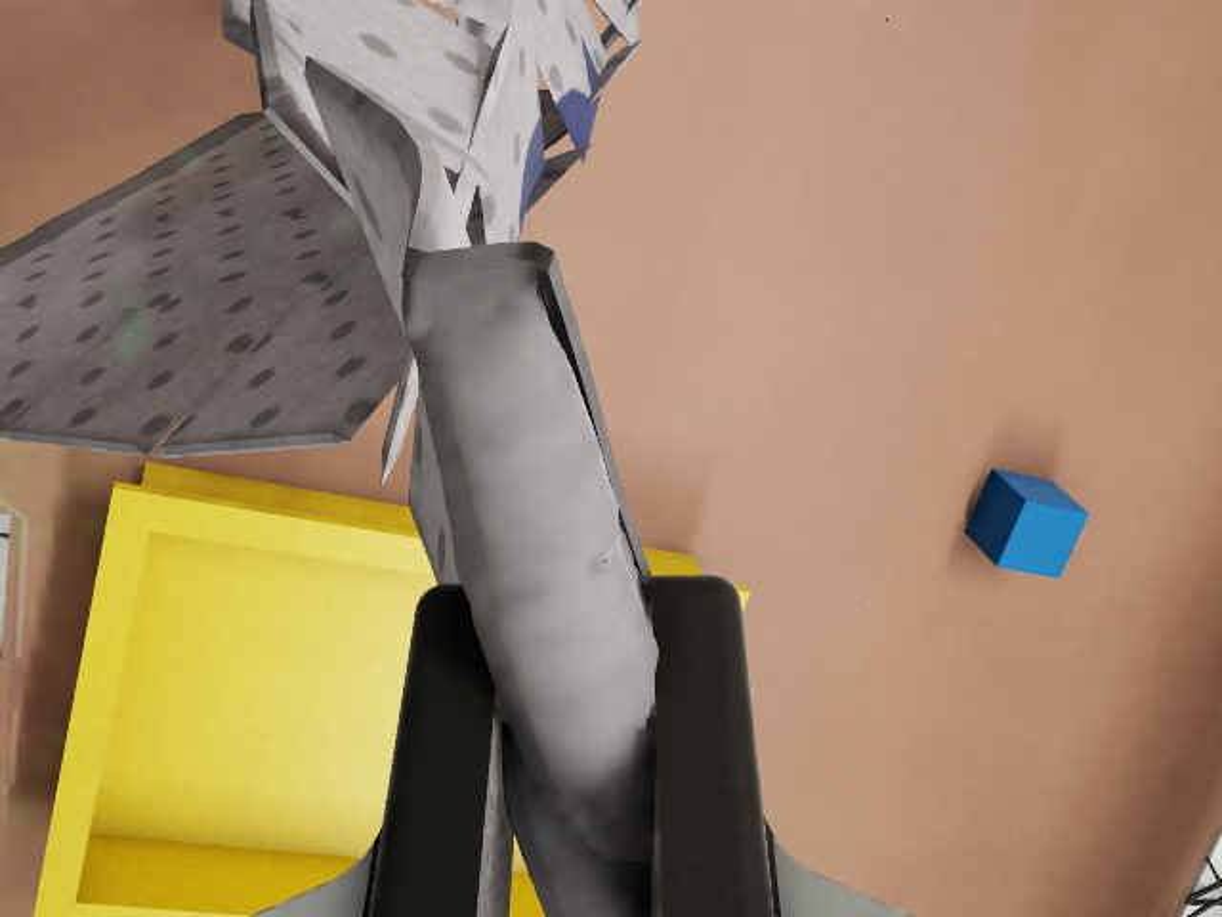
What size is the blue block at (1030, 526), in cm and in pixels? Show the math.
Physical span ≈ 7.0 cm
Edges: (975, 503), (1074, 545)
Span in the image = √((1074 - 975)² + (545 - 503)²) = 108 px
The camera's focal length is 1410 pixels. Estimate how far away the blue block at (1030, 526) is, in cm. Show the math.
Depth = focal length × physical span / span in the image = 1410 × 7.0 / 108 = 91.4 cm
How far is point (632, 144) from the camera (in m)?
0.80
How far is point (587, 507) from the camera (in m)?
0.09
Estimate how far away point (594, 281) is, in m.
0.83
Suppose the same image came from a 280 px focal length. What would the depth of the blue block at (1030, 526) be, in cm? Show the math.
Depth = focal length × physical span / span in the image = 280 × 7.0 / 108 = 18.1 cm
